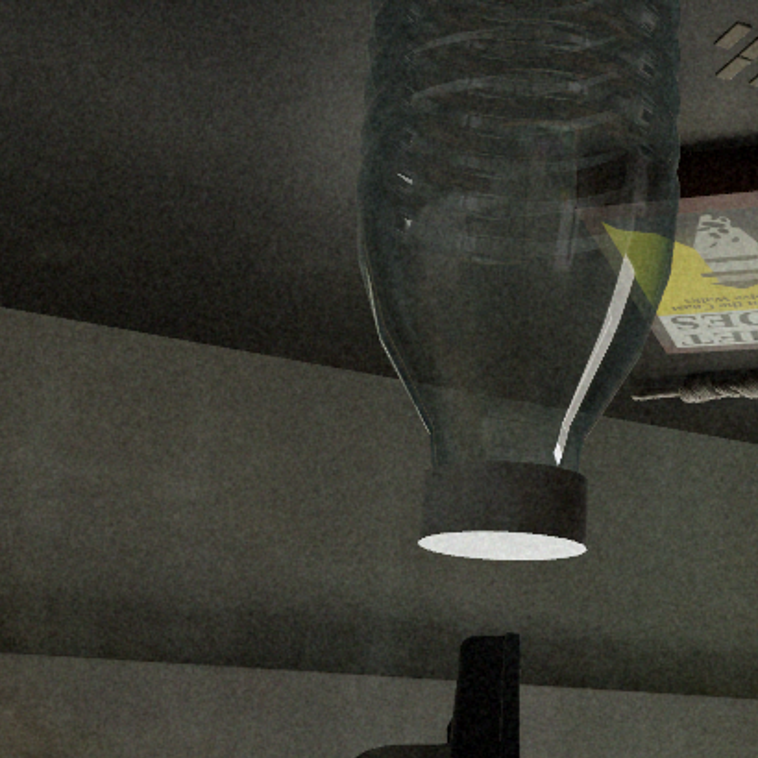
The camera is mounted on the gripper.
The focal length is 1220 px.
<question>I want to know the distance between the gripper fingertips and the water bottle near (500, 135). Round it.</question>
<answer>10cm away.</answer>
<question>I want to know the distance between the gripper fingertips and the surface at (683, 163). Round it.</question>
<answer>35cm away.</answer>
